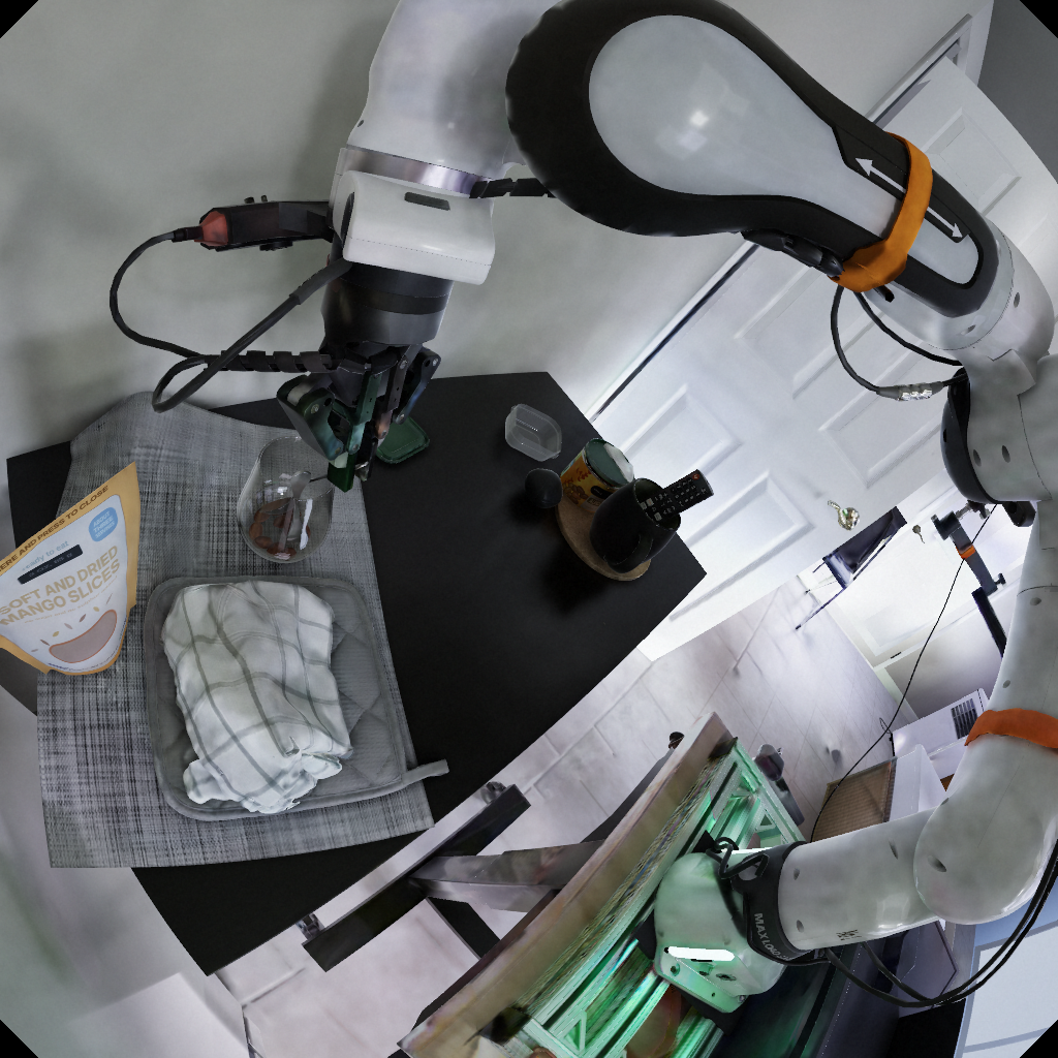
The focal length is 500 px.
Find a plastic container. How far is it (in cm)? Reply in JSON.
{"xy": [531, 433], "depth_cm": 79.3}
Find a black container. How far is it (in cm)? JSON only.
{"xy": [631, 538], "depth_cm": 63.4}
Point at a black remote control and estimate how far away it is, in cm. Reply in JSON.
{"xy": [683, 496], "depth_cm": 65.0}
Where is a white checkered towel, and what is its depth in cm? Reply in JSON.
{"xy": [277, 639], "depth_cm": 32.6}
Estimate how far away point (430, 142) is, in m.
0.174
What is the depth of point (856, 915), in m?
0.247
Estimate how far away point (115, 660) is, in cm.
29.5
